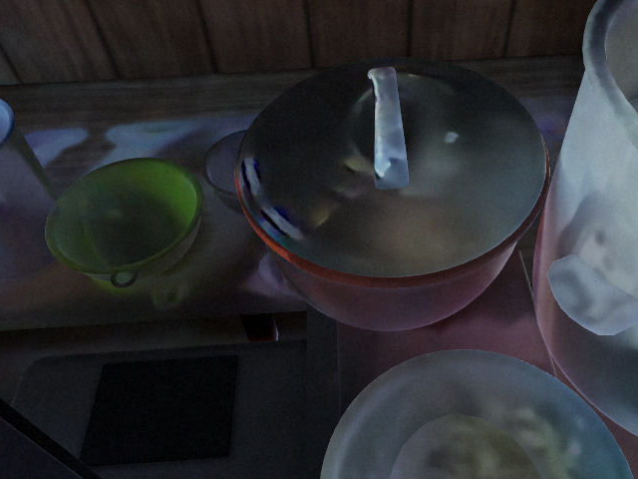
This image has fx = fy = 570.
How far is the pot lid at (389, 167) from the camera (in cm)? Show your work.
Physical span ≈ 27.0 cm
Edge pixels: (239, 167), (546, 167)
Span in the image = 546 − 239 = 307 px
Distance = focal length × physical span / span in the image = 570 × 27.0 / 307 = 50.1 cm
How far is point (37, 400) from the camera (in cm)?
81.4
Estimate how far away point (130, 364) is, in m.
0.838
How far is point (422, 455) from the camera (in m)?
0.422
